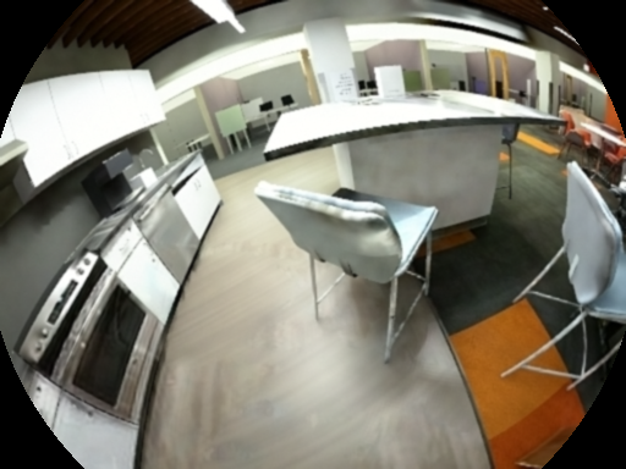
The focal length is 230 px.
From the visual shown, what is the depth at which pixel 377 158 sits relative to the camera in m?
1.122

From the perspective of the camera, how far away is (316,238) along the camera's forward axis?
25.55 inches

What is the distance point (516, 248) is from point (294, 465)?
1934mm

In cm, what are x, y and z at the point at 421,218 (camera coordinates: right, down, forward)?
(40.2, -6.1, 77.1)

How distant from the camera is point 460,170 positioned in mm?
1178

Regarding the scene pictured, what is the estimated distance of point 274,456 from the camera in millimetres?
663

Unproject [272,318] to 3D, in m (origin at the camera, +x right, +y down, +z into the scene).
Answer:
(-0.257, 0.525, 1.332)

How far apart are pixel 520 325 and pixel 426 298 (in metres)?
0.630

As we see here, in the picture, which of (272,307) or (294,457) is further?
(272,307)

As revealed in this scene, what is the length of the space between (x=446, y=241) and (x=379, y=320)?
2.690ft

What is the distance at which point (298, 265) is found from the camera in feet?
5.436

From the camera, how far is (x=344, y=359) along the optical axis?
1022 millimetres

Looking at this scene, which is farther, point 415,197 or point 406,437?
point 415,197

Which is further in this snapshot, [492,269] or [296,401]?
[492,269]

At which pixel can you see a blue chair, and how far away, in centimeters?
(335, 222), 48.5 centimeters

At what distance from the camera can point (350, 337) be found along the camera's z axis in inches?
43.90

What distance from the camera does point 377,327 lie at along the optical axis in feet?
3.673

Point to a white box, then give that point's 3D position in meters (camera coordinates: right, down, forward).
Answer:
[394,84], at (0.647, -1.192, 1.440)

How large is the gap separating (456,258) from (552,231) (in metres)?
1.105
